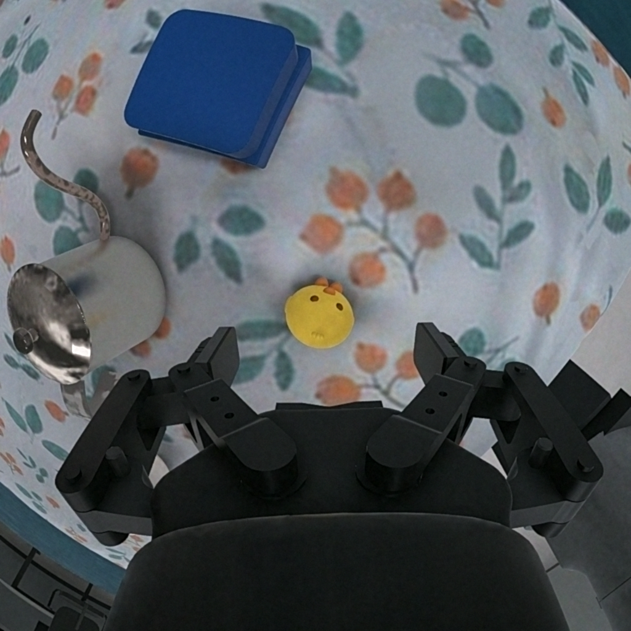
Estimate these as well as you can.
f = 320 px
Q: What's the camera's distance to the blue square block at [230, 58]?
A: 101 mm
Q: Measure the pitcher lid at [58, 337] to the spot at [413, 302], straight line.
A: 192 mm
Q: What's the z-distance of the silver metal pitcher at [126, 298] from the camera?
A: 148 mm
